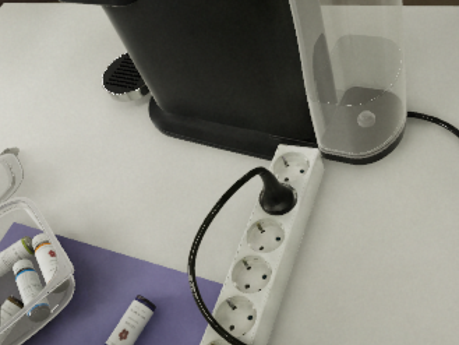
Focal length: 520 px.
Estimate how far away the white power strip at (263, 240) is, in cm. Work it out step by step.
Actual size ≈ 5.7 cm
Opposite edges: (244, 234), (297, 252)
Size in pixels = √((297 − 244)² + (252 − 234)²) = 56 px
Distance = focal length × actual size / size in pixels = 520 × 5.7 / 56 = 52.9 cm
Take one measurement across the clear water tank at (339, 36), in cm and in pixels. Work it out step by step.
Actual size ≈ 9.7 cm
Opposite edges: (297, 38), (402, 34)
Size in pixels = √((402 − 297)² + (38 − 34)²) = 105 px
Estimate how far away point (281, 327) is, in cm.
48.7
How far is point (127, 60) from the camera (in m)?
0.751
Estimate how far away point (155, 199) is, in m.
0.627
